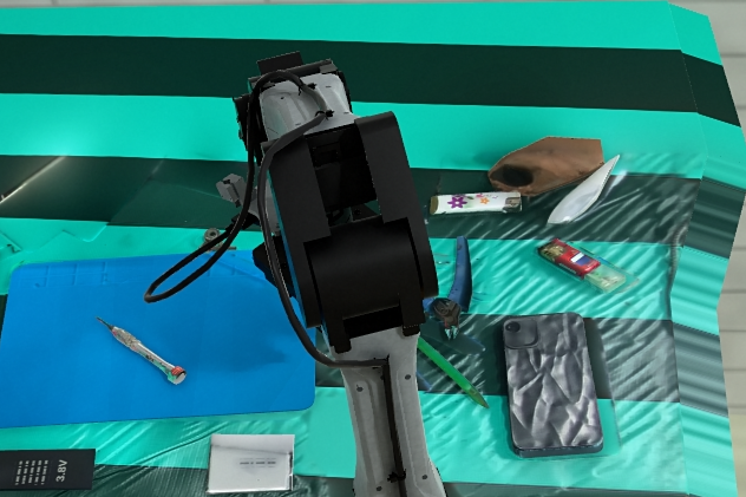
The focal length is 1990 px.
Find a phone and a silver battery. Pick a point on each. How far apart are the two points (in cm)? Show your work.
Phone: at (553, 354), depth ~ 173.2 cm
Silver battery: at (240, 471), depth ~ 169.8 cm
Gap across the image ~ 28.8 cm
Depth gap = 173.2 - 169.8 = 3.4 cm
Straight-line distance = sqrt(gap across the image**2 + depth gap**2) = sqrt(28.8**2 + 3.4**2) = 29.0 cm
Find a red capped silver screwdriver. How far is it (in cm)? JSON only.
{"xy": [172, 373], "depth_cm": 176.4}
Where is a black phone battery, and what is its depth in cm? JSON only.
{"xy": [41, 463], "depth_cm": 172.7}
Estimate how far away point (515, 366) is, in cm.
172.8
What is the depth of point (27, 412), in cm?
176.7
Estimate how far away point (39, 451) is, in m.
1.736
